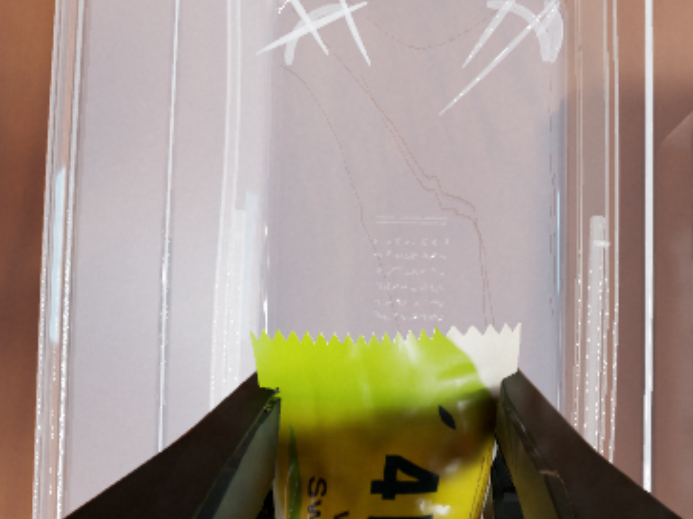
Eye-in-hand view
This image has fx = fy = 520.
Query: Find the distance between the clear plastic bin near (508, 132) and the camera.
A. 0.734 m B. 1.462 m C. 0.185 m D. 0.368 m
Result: C
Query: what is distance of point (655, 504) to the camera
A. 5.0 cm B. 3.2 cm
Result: A
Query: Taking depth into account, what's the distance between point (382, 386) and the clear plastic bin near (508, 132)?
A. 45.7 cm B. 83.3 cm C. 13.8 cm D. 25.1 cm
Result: C
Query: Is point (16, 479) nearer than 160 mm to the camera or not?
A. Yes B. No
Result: B
